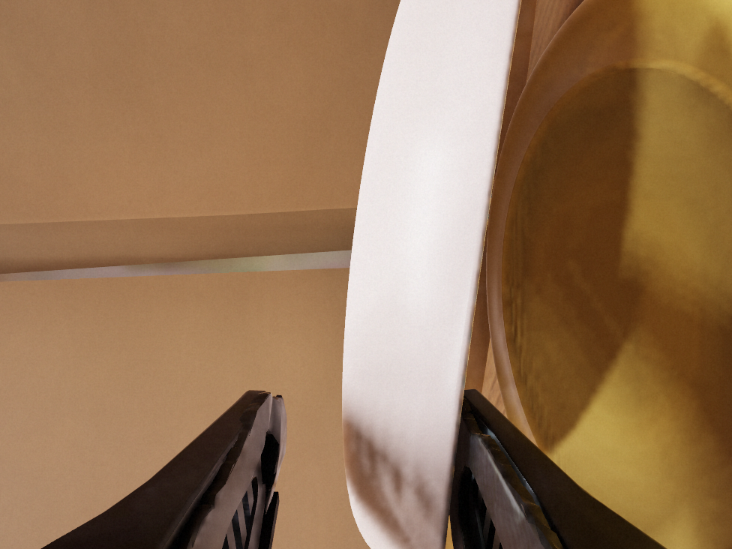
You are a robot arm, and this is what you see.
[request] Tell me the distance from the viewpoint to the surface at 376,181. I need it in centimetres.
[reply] ~8.1 cm.
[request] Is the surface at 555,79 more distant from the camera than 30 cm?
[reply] No.
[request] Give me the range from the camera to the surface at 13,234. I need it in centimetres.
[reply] ~58.1 cm.
